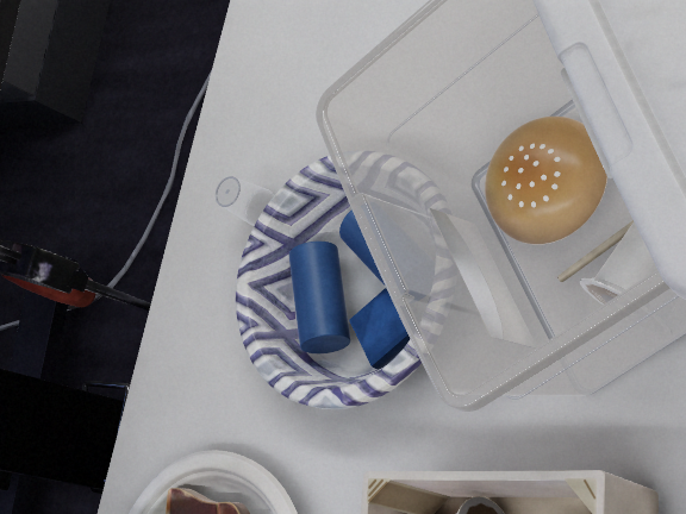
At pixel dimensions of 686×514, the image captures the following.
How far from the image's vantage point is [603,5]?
598 millimetres

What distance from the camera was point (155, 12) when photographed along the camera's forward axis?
2.16m

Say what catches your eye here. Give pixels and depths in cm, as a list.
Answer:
- toy bun (550, 190): 70.9 cm
- wooden chopstick (591, 257): 70.7 cm
- blue cylinder (326, 315): 77.0 cm

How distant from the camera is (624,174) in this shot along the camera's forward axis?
566mm

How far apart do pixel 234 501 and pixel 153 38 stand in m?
1.45

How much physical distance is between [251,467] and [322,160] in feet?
0.60

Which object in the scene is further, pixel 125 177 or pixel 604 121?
pixel 125 177

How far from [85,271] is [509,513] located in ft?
4.85

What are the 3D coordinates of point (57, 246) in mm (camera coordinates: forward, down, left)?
(2141, -16, 455)

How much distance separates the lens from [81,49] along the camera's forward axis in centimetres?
218.6

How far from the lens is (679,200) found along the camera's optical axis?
54.9cm

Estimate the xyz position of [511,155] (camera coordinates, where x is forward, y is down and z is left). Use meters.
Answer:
(0.729, -0.055, -0.091)

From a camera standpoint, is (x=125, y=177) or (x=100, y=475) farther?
(x=125, y=177)

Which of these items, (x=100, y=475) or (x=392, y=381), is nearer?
(x=392, y=381)

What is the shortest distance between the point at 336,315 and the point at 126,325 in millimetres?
1267

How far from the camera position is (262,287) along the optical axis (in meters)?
0.80

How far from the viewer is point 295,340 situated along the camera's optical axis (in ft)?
2.62

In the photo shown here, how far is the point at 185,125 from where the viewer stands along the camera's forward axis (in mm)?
2032
